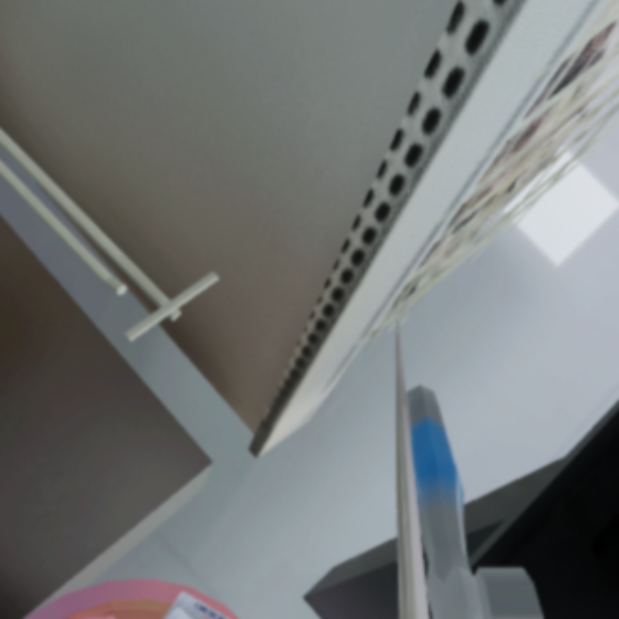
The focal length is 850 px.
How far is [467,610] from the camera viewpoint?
0.086 m

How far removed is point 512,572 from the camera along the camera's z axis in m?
0.098

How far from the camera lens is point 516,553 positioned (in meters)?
0.224

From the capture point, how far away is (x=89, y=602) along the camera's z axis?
0.608 m

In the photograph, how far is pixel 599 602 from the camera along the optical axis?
0.717 ft

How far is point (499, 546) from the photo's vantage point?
0.230 m

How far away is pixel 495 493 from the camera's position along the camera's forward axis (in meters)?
0.438

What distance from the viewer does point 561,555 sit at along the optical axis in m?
0.222
